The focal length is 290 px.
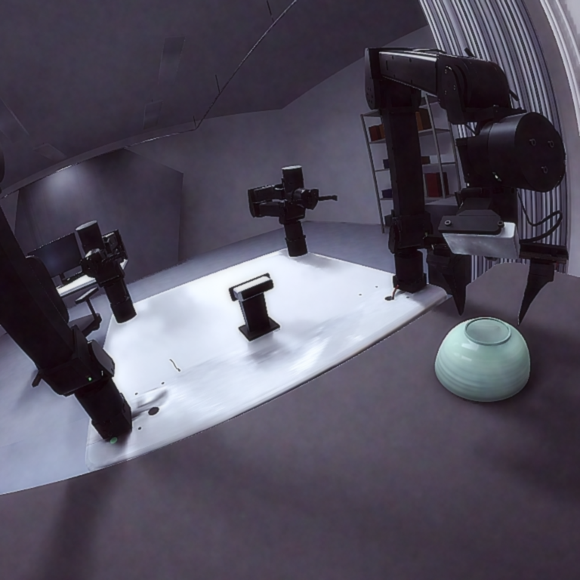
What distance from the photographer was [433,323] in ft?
1.430

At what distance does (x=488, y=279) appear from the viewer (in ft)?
1.721

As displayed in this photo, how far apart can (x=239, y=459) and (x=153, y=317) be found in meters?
0.561

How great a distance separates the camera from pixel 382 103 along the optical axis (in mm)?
396

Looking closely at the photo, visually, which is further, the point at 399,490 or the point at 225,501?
the point at 225,501

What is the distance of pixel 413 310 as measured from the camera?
19.19 inches

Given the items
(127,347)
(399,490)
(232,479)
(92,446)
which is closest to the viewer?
(399,490)

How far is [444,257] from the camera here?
0.903 feet

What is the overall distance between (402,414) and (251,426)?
18.0 cm

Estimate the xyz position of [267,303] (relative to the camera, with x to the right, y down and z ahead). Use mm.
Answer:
(-51, 32, 654)

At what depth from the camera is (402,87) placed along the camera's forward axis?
14.37 inches

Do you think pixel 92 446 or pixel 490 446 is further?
pixel 92 446

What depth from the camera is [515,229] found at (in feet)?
0.552

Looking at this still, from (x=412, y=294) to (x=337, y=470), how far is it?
0.399 metres

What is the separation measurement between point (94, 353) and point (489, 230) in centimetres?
41.7

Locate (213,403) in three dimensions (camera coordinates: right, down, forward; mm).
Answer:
(-107, 159, 371)

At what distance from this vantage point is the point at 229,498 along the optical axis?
8.98 inches
